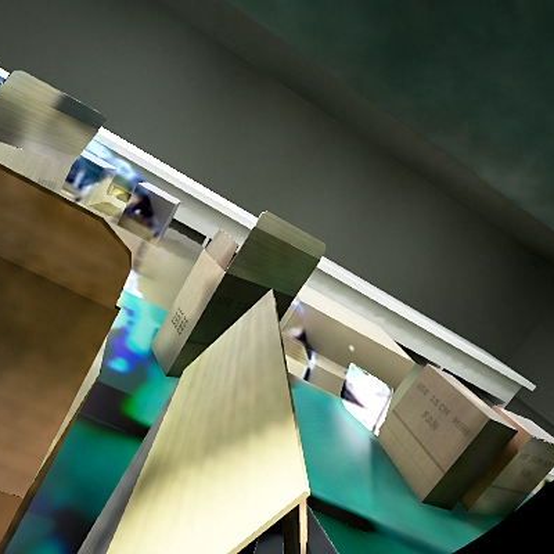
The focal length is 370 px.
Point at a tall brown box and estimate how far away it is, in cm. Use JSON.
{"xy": [441, 410], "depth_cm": 81.6}
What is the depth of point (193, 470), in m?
0.137
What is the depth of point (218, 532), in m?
0.097
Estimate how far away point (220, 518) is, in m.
0.100
